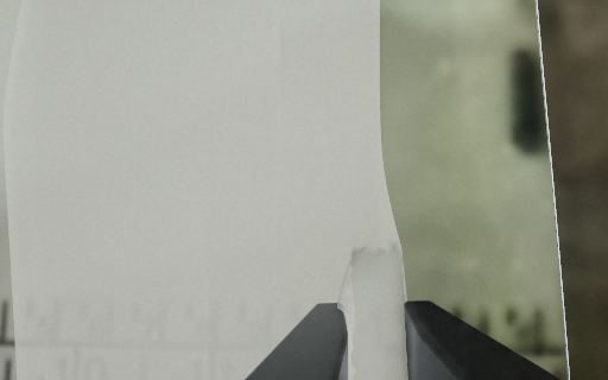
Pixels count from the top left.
Find the depth of the spot at (450,51). [cm] Round it.
14 centimetres or so.

Find the depth of the spot at (449,1). [cm] Round it.
14 centimetres or so.

Find the depth of the spot at (538,323). [cm] Round it.
13 centimetres or so.

Find the depth of the spot at (302,367). [cm] Round it.
8 centimetres or so.

